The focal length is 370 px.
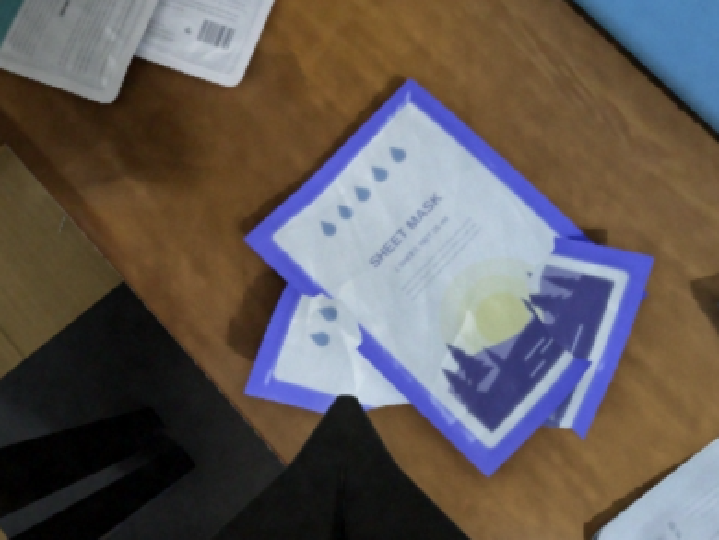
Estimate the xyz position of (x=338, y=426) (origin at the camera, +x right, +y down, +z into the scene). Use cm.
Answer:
(-0.4, 2.8, 6.1)

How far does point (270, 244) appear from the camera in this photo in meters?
0.188

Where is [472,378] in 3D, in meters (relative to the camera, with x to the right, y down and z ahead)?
(0.055, 0.056, 0.174)

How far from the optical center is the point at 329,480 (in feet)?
0.143

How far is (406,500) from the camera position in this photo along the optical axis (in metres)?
0.039

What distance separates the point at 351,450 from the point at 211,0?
0.256 metres

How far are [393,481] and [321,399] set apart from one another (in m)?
0.135

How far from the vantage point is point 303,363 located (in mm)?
170

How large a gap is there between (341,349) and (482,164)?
4.71 inches

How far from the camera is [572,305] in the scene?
0.182 m

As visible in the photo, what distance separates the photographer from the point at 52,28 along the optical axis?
0.216 m

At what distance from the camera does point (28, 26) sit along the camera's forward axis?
21.7 cm

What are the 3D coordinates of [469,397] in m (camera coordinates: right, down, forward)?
(0.052, 0.064, 0.172)

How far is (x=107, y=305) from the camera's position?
2.308ft

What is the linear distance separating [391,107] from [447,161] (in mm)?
42

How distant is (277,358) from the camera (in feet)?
0.546
